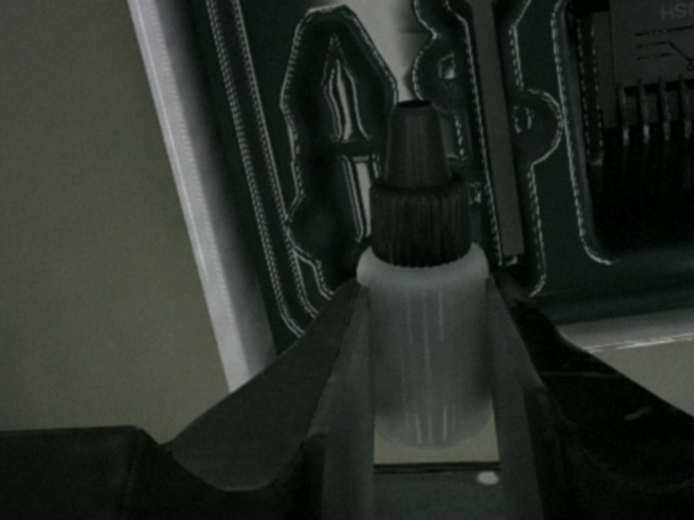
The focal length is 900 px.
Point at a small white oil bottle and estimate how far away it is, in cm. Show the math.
Pixel: (442, 333)
Edge pixels: (373, 349), (487, 344)
Apparent span = √((487 - 373)² + (349 - 344)²) = 114 px
Actual span ≈ 1.8 cm
Distance = focal length · actual span / apparent span = 900 · 1.8 / 114 = 14.2 cm
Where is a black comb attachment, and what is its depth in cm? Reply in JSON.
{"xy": [631, 39], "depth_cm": 19.4}
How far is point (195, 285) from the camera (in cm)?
26.3
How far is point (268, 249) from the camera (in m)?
0.195
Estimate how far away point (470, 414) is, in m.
0.142
